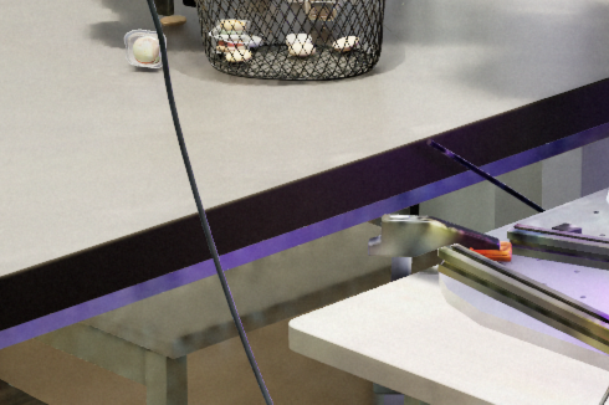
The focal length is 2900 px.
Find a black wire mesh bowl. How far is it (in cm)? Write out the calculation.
Position in the image: (213, 62)
Edge pixels: (196, 4), (385, 4)
Span in the image = 385 − 196 = 189 px
Actual span ≈ 17.3 cm
Distance from the camera = focal length × actual span ÷ span in the image = 2900 × 17.3 ÷ 189 = 265.4 cm
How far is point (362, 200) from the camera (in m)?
2.321
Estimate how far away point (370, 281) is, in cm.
290.8
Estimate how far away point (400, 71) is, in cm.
254.8
